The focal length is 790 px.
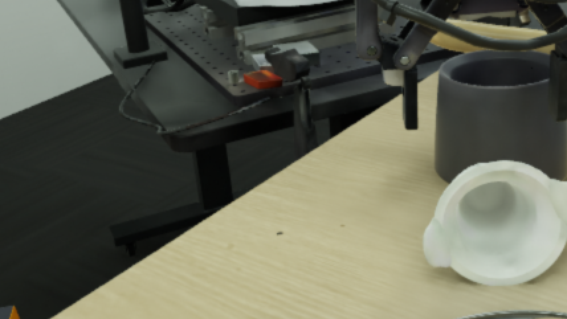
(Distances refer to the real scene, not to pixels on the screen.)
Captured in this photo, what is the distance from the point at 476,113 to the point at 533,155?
0.160 ft

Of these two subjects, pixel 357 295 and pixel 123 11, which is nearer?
pixel 357 295

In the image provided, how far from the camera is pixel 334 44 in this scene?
38.25 inches

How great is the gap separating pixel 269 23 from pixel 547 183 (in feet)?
1.846

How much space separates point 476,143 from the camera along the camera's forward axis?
55.0cm

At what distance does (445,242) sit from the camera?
1.503ft

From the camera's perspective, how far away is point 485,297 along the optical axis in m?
0.453

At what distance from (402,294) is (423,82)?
1.195 ft

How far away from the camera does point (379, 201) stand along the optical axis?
0.568 metres

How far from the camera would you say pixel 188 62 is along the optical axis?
1003 millimetres

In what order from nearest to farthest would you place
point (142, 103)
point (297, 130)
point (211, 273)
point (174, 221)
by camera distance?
point (211, 273) < point (297, 130) < point (142, 103) < point (174, 221)

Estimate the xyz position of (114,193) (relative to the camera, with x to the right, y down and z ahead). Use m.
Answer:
(-0.507, 0.103, 2.338)

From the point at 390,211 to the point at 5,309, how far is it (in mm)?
391

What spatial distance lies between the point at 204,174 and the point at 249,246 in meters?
1.447

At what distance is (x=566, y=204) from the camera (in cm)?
44.6

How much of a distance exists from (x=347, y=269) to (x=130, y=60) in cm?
60.8

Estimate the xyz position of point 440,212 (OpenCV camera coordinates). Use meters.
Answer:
(0.090, 0.030, 0.456)

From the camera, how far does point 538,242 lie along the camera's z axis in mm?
463

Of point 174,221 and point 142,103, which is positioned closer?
point 142,103

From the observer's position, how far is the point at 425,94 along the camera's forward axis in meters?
0.754

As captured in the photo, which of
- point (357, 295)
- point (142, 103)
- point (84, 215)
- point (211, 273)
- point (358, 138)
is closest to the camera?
point (357, 295)

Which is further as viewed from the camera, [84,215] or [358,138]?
[84,215]

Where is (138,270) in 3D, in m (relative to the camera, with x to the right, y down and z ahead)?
(-0.095, 0.073, 0.512)
